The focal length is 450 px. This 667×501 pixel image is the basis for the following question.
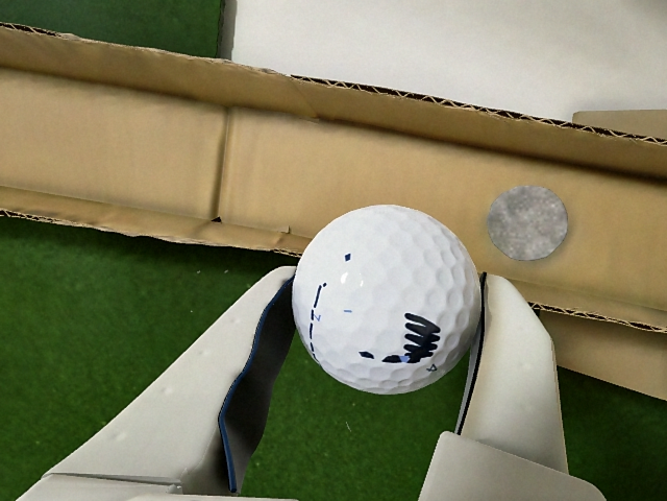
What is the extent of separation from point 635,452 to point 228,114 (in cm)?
23.8

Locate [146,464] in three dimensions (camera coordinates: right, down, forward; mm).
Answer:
(-25, 29, 60)

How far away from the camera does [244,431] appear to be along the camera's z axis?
7.6cm

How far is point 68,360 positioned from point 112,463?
169 mm

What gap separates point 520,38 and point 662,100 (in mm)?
69

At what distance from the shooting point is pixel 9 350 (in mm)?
202

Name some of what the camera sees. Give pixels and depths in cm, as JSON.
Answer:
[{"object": "white golf ball", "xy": [377, 317], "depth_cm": 8.4}]

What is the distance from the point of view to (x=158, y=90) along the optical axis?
0.187 meters

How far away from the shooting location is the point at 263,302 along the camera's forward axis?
9.5 cm

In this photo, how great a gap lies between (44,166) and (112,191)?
3.0 centimetres

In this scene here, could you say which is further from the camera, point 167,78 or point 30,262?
point 30,262

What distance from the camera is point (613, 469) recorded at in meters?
0.207

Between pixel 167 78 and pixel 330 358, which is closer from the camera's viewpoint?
pixel 330 358

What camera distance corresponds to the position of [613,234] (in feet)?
0.533

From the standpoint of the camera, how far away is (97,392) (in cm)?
20.4

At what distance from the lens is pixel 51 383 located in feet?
0.668

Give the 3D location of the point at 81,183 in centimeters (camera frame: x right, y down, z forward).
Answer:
(-10.8, -2.9, 19.2)
